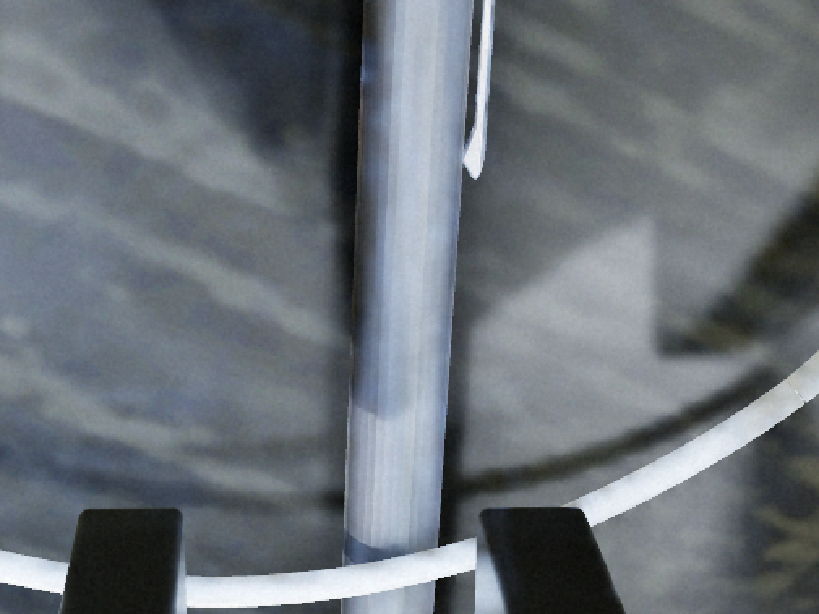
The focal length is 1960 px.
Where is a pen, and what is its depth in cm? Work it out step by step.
Location: (414, 214)
Edges: (358, 166), (481, 171)
Apparent size = √((481 − 358)² + (171 − 166)²) = 123 px
Actual size ≈ 1.0 cm
Distance = focal length × actual size / apparent size = 1960 × 1.0 / 123 = 15.9 cm
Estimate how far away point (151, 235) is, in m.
0.174
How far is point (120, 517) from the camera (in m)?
0.131
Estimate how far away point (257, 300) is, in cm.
17.7
